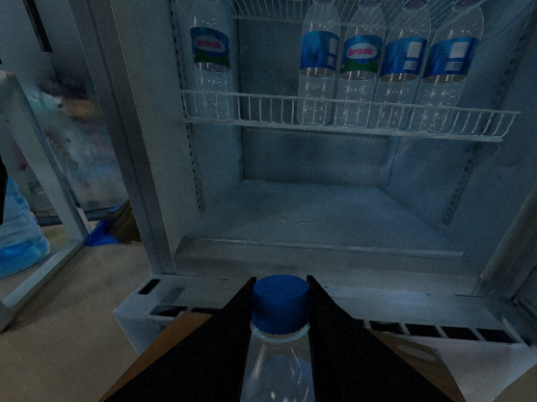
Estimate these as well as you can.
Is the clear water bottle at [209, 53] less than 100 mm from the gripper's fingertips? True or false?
false
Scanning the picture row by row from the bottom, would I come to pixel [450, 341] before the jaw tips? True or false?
true
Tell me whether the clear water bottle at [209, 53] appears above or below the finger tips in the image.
above
